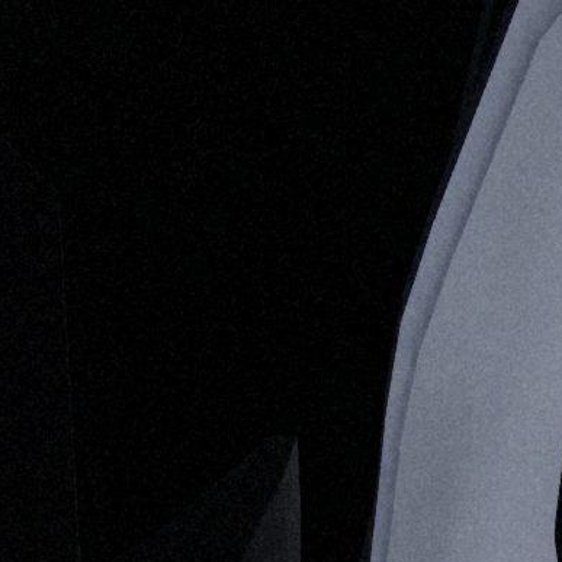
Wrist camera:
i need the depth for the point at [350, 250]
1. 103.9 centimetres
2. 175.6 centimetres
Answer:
1.
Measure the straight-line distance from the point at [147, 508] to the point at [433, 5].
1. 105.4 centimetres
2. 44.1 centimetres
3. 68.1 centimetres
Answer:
3.
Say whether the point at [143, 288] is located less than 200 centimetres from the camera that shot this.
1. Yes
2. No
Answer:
1.
